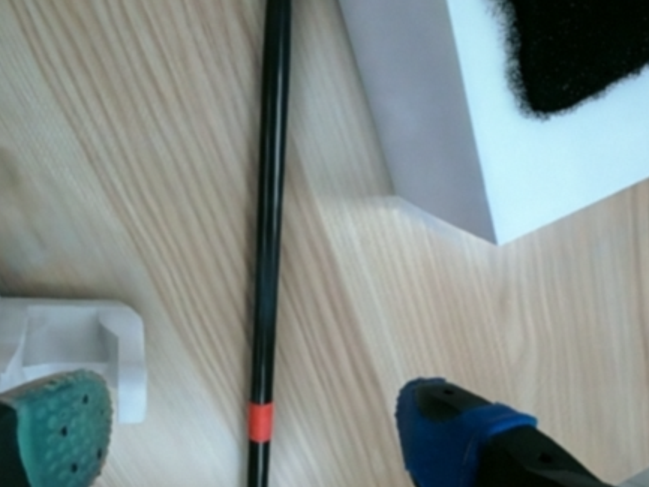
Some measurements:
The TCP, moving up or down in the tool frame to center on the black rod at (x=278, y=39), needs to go 7.1 cm up.
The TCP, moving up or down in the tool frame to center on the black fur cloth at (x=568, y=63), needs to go 6.5 cm up.
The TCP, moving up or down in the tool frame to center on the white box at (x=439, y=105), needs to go 5.2 cm up.
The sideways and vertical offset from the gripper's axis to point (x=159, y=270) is 5.0 cm left and 1.9 cm down.
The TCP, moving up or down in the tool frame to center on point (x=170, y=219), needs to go 0.3 cm up.
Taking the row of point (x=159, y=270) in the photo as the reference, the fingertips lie below it.
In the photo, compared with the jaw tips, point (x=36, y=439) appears lower.
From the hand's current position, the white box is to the right.
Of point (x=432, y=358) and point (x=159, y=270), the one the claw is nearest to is point (x=159, y=270).
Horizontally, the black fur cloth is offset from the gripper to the right.
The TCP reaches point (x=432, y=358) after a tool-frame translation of 8.5 cm right, 8.3 cm down and 13.8 cm forward.
